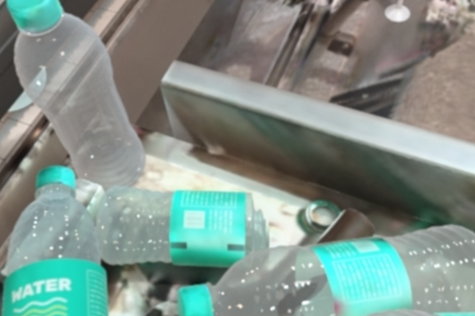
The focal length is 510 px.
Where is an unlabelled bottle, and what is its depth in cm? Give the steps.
Position in the image: (106, 140)
Edges: (47, 117), (116, 88)
Size in the image = √((116 - 47)² + (117 - 88)²) = 75 px
Actual size ≈ 5.6 cm
Distance from the camera = focal length · actual size / size in the image = 510 · 5.6 / 75 = 38.1 cm
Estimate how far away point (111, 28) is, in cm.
54.9
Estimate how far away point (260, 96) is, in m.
0.409
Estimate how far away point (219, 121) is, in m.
0.437
